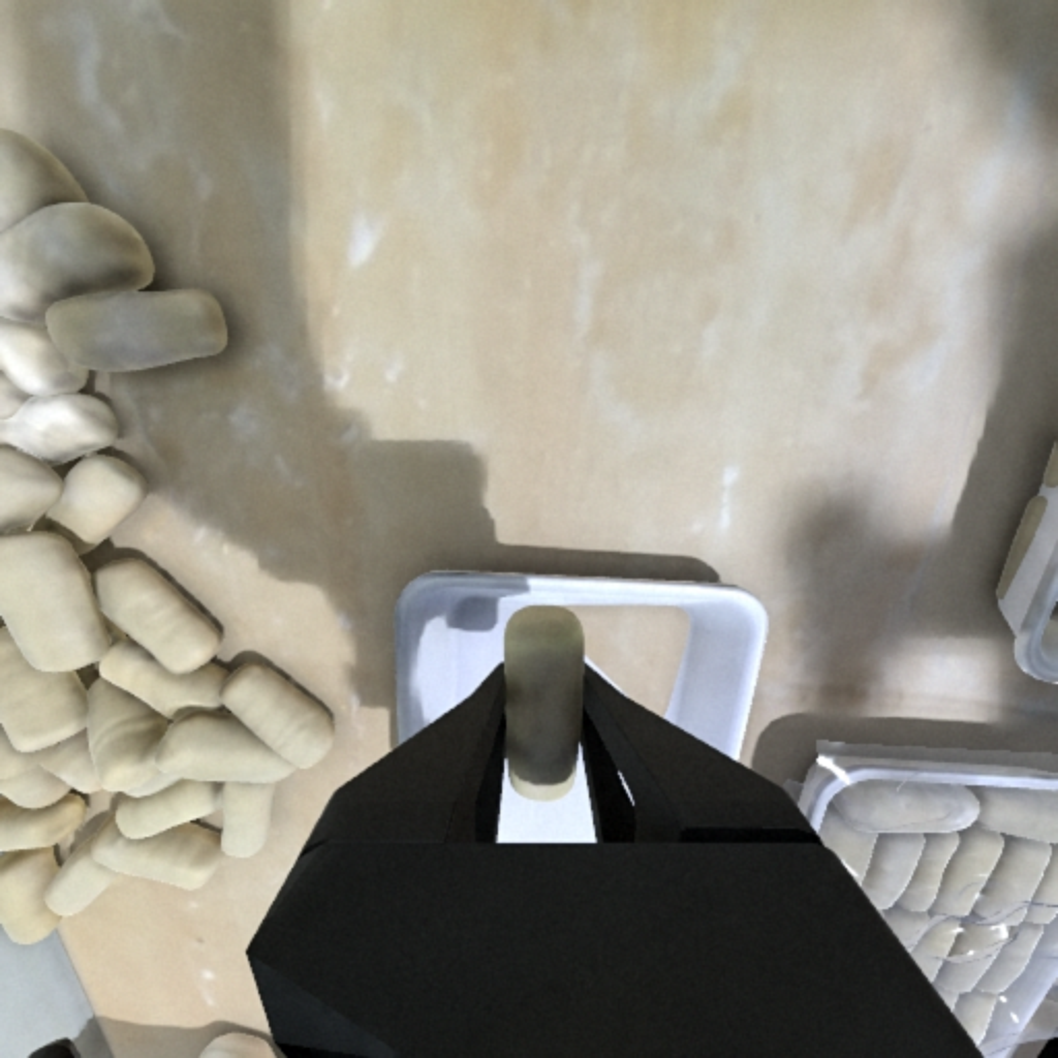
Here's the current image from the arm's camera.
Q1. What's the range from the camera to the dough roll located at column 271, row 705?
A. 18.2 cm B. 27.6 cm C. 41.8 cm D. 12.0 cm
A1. A

